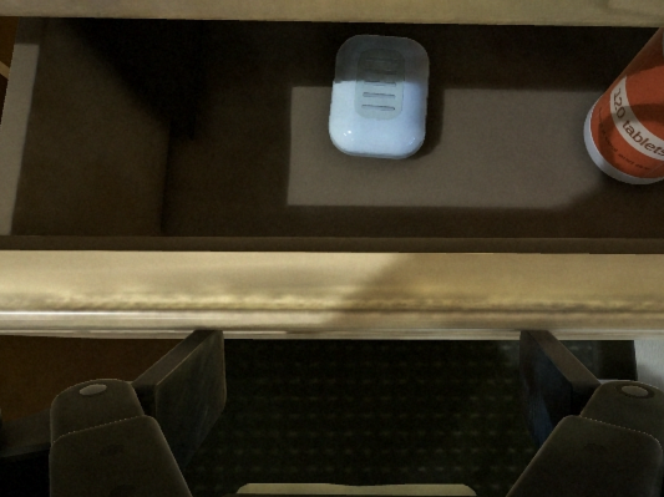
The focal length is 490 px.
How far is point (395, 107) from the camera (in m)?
0.221
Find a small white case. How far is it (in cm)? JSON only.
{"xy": [388, 115], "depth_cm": 22.0}
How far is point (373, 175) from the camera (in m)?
0.238
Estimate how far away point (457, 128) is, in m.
0.243
